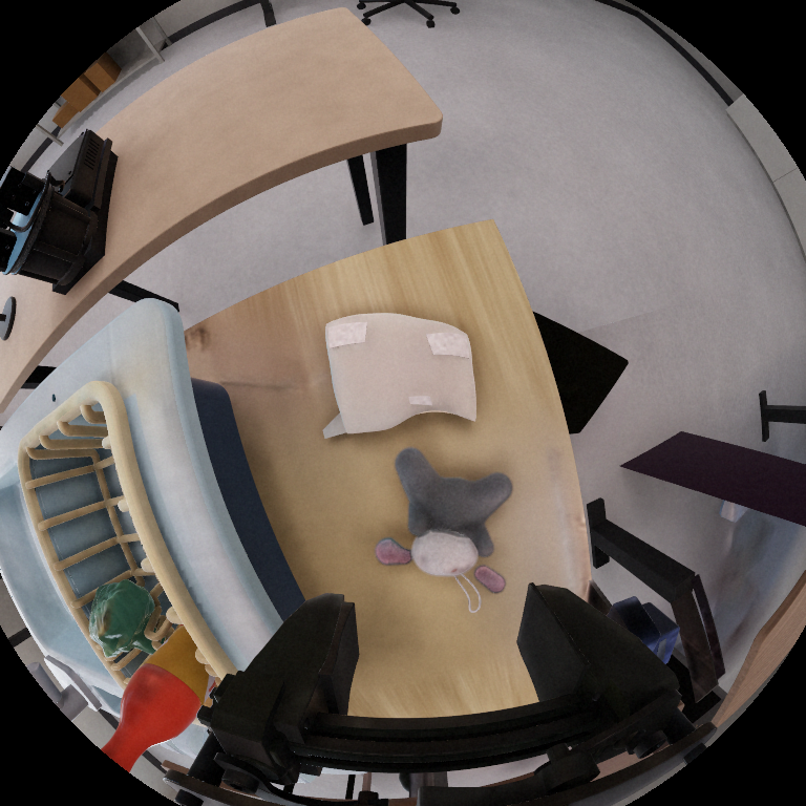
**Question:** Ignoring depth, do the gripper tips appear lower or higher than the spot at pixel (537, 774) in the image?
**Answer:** higher

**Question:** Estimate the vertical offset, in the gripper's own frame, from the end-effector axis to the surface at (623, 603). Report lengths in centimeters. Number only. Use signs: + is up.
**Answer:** -5.4

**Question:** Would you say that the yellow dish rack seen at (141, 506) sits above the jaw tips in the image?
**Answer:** yes

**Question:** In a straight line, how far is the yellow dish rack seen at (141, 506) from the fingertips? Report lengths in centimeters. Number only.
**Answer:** 10.7

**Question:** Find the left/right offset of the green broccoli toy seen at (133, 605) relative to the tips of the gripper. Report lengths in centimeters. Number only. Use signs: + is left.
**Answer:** +15.4

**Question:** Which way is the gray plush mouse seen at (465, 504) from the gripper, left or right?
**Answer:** right

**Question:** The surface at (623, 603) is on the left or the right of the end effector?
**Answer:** right

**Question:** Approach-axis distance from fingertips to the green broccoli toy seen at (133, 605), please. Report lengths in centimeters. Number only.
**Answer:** 2.3

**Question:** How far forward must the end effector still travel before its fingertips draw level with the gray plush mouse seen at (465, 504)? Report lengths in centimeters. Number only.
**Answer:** 7.3

